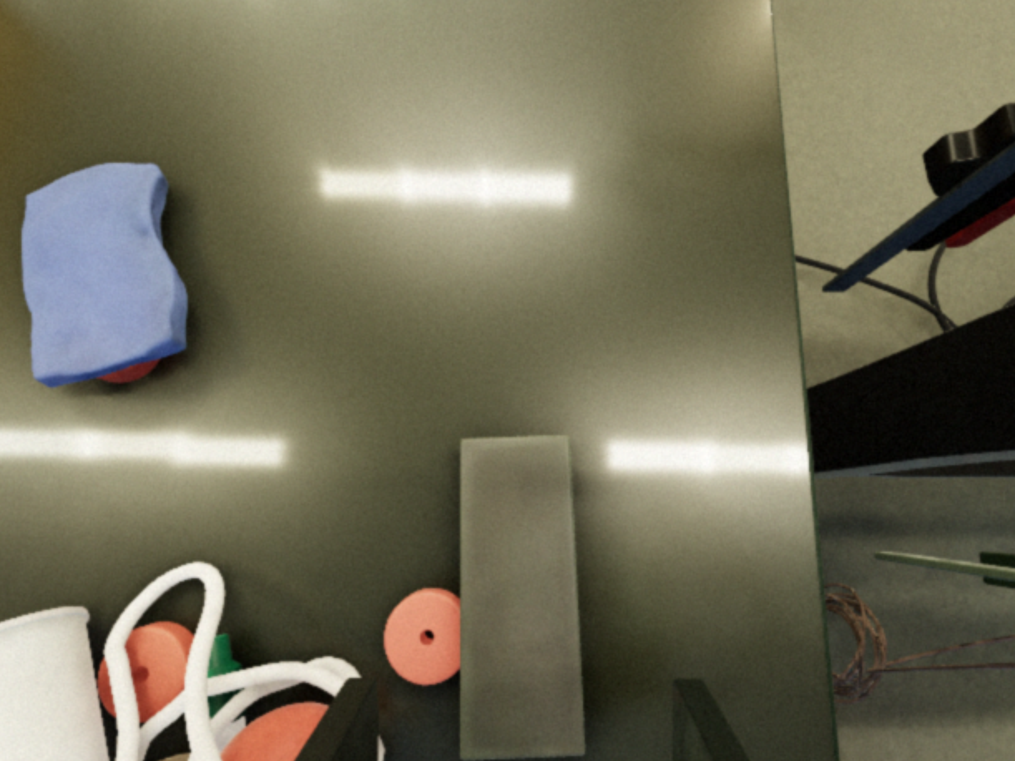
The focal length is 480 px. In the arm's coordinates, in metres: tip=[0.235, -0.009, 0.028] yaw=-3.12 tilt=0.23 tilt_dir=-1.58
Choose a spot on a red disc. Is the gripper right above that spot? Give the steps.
Red disc: pixel (432, 612)
Where the gripper would land: (527, 627)
Offset right in the image ≈ -0.040 m
Offset up in the image ≈ 0.003 m
Image right, in the arm's axes = (cos(yaw), sin(yaw)) = (cos(-3.12), sin(-3.12)) = (-1.000, -0.022)
Image up, in the arm's axes = (-sin(yaw), cos(yaw)) = (0.022, -1.000)
Move = offset right * image right + offset up * image up = -0.040 * (-1.000, -0.022) + 0.003 * (0.022, -1.000) = (0.040, -0.002) m
Target = tip + move = (0.235, -0.009) + (0.040, -0.002) = (0.275, -0.011) m
Distance to move = sqrt(0.040^2 + (-0.002)^2) = 0.040 m
Lined up (within 0.02 m)? 0.040 >= 0.02, so no
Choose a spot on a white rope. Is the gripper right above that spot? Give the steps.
White rope: pixel (115, 653)
Where the gripper would land: (527, 627)
Offset right in the image ≈ -0.161 m
Offset up in the image ≈ -0.010 m
Image right, in the arm's axes = (cos(yaw), sin(yaw)) = (cos(-3.12), sin(-3.12)) = (-1.000, -0.022)
Image up, in the arm's axes = (-sin(yaw), cos(yaw)) = (0.022, -1.000)
Move = offset right * image right + offset up * image up = -0.161 * (-1.000, -0.022) + (-0.010) * (0.022, -1.000) = (0.161, 0.014) m
Target = tip + move = (0.235, -0.009) + (0.161, 0.014) = (0.396, 0.005) m
Distance to move = sqrt(0.161^2 + 0.014^2) = 0.162 m
Lined up (within 0.02 m)? 0.162 >= 0.02, so no
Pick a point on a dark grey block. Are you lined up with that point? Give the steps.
Dark grey block: pixel (507, 510)
Where the gripper would land: (527, 627)
Offset right in the image ≈ -0.008 m
Offset up in the image ≈ 0.044 m
Image right, in the arm's axes = (cos(yaw), sin(yaw)) = (cos(-3.12), sin(-3.12)) = (-1.000, -0.022)
Image up, in the arm's axes = (-sin(yaw), cos(yaw)) = (0.022, -1.000)
Move = offset right * image right + offset up * image up = -0.008 * (-1.000, -0.022) + 0.044 * (0.022, -1.000) = (0.009, -0.044) m
Target = tip + move = (0.235, -0.009) + (0.009, -0.044) = (0.244, -0.053) m
Distance to move = sqrt(0.009^2 + (-0.044)^2) = 0.045 m
Lined up (within 0.02 m)? 0.045 >= 0.02, so no
